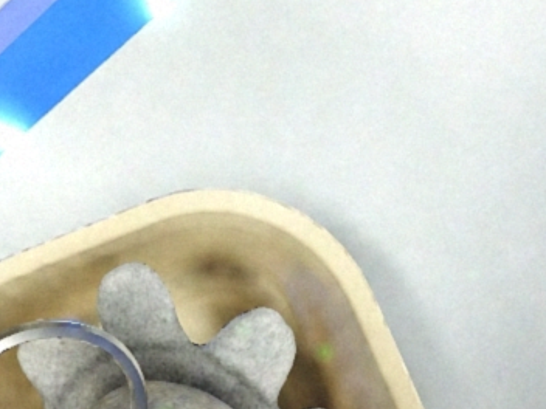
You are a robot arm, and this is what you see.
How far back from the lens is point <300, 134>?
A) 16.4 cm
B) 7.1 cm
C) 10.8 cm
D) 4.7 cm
A
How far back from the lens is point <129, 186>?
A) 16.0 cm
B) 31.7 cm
A
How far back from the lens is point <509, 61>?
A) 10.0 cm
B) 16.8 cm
B
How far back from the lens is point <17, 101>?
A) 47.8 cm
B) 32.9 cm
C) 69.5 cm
A
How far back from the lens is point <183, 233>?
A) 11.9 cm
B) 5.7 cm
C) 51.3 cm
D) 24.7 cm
A
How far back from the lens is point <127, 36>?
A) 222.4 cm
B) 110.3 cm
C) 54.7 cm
C
